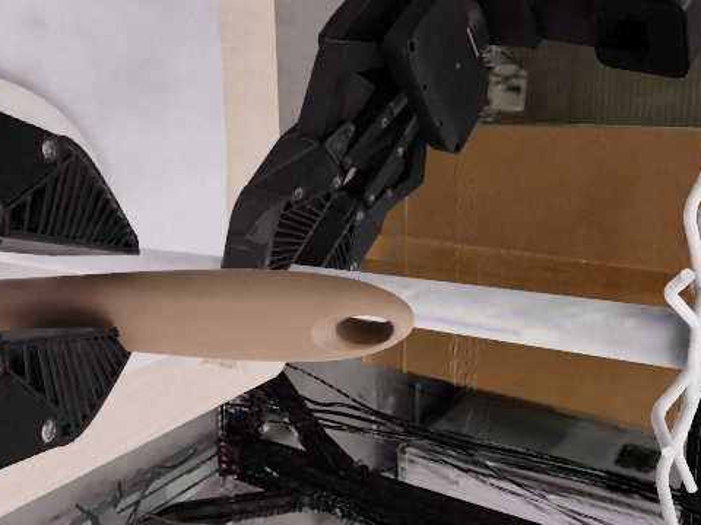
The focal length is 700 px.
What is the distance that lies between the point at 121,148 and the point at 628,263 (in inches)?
59.70

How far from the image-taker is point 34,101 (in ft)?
1.49

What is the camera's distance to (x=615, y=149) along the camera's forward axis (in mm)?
1752

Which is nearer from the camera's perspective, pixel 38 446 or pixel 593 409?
pixel 38 446

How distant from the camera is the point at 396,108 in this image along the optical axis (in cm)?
32.5

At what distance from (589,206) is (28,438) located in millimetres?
1793

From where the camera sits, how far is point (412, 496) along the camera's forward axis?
1405 mm

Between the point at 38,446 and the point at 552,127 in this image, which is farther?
the point at 552,127

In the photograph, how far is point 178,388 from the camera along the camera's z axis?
63.7 centimetres

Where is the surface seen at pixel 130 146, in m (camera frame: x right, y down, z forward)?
(-0.170, -0.090, 0.539)

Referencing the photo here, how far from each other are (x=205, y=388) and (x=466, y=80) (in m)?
0.43

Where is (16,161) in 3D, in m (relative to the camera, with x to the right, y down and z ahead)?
(-0.066, -0.020, 0.137)

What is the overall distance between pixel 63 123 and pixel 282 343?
36.9cm

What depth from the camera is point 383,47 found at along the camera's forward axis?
1.019 ft

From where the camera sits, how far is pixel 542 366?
188.0cm

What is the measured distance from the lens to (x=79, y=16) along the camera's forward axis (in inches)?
19.30

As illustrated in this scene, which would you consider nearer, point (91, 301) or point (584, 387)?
point (91, 301)
